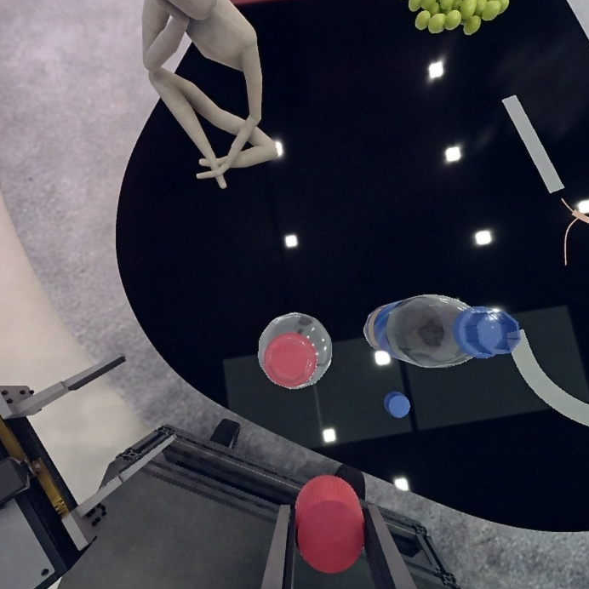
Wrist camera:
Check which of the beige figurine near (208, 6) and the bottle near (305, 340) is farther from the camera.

The beige figurine.

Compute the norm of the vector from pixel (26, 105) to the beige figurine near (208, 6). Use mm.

1060 mm.

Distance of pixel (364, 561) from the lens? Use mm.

335 mm.

